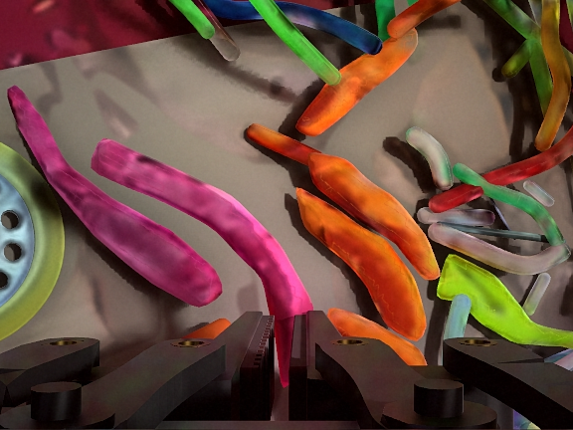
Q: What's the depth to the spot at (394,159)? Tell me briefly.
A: The spot at (394,159) sits 10.8 inches from the camera.
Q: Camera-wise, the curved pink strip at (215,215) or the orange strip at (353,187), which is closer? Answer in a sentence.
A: In this photo, of the curved pink strip at (215,215) and the orange strip at (353,187), the one closer to the camera is the curved pink strip.
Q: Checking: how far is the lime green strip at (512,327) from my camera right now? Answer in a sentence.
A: The lime green strip at (512,327) has a depth from the camera of 10.7 inches.
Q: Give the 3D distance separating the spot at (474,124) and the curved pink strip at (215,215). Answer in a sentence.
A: distance from the spot at (474,124) to the curved pink strip at (215,215) is roughly 5.3 inches
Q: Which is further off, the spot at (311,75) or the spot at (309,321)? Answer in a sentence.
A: Of the spot at (311,75) and the spot at (309,321), the one farther from the camera is the spot at (311,75).
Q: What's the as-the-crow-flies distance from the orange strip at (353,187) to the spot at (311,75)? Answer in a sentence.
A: Taking depth into account, the orange strip at (353,187) and the spot at (311,75) are 1.8 inches apart.
